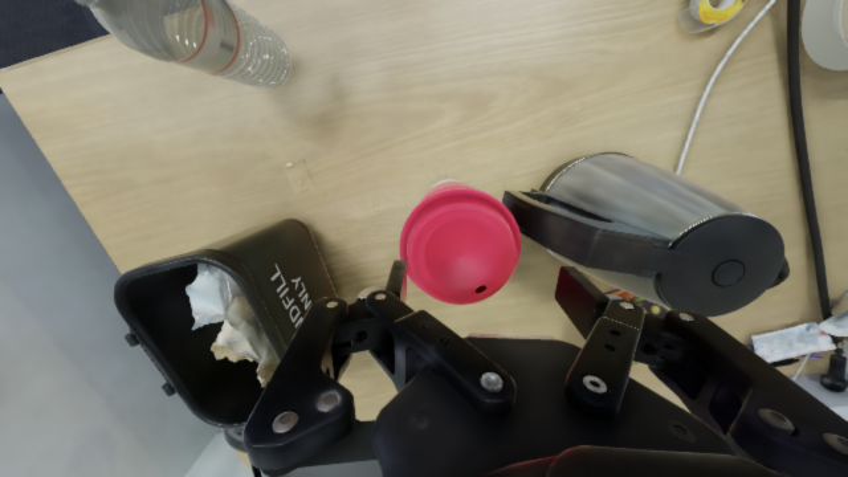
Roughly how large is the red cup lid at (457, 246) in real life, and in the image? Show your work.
Physical size ~ 8.8 cm
Edge pixels: (418, 287), (501, 203)
Size in the image = sqrt((501 - 418)**2 + (287 - 203)**2) = 118 px
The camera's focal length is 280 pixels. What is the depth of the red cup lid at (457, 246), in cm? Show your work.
Depth = focal length * physical size / size in the image = 280 * 8.8 / 118 = 20.9 cm
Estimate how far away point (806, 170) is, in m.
0.332
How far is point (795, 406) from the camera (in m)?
0.069
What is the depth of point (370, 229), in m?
0.388
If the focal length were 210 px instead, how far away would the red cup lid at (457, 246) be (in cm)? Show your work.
Depth = focal length * physical size / size in the image = 210 * 8.8 / 118 = 15.7 cm
